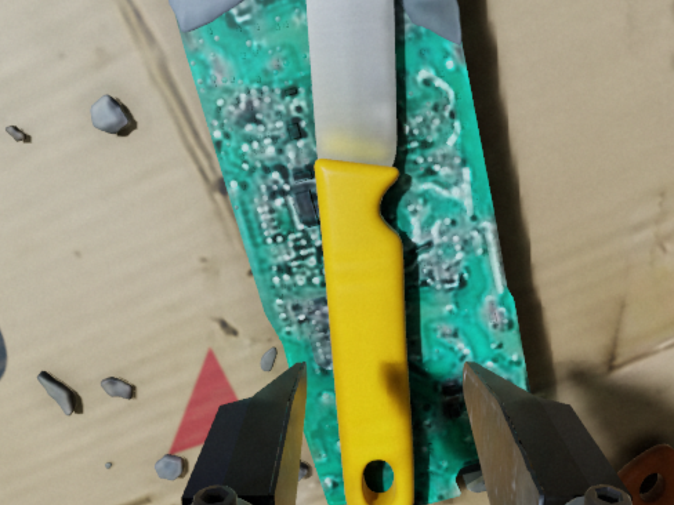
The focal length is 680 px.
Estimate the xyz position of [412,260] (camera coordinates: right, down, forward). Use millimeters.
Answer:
(21, 2, 187)

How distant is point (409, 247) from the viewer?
186mm

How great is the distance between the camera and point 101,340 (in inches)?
8.88

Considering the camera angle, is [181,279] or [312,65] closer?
[312,65]

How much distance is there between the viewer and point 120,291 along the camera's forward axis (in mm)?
222

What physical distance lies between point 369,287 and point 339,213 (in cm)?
2.1

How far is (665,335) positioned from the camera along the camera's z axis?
0.733 feet

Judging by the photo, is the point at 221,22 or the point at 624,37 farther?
the point at 624,37

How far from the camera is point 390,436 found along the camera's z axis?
18.6 centimetres

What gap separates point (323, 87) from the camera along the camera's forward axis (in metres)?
0.170

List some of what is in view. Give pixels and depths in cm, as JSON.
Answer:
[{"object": "small grey chunk", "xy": [112, 112], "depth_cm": 20.4}, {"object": "yellow handled knife", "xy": [358, 126], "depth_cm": 17.2}]

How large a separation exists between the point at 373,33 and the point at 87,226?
0.111 metres

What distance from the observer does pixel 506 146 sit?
0.209m

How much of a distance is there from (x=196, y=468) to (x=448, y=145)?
0.379 feet

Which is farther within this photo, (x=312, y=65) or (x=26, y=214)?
(x=26, y=214)

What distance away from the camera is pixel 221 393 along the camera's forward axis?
0.230m

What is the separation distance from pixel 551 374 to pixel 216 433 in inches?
6.14

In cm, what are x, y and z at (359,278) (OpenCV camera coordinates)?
(0.6, 0.7, 17.6)
